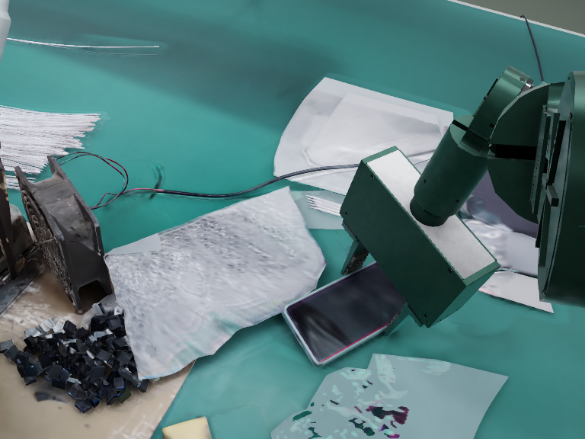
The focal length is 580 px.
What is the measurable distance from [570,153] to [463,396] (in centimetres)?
51.6

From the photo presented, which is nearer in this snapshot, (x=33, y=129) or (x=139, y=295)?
(x=139, y=295)

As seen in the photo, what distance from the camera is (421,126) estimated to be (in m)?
0.886

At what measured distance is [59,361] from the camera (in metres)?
0.567

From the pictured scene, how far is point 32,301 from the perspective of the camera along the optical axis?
24.74 inches

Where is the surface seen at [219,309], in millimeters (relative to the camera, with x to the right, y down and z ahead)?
(-75, 93, 593)

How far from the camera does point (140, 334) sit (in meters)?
0.564

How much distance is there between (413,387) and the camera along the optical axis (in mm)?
592

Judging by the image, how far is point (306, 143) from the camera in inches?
33.11

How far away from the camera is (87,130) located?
0.831m

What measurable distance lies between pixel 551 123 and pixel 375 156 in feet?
1.143

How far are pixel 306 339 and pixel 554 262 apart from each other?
1.616ft

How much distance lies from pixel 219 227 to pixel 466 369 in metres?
0.318

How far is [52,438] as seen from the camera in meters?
0.529

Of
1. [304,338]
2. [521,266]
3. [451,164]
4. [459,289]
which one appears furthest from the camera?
[521,266]

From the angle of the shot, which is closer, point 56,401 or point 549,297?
point 549,297

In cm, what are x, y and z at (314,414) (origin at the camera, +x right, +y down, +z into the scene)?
(2.1, 19.2, 57.0)
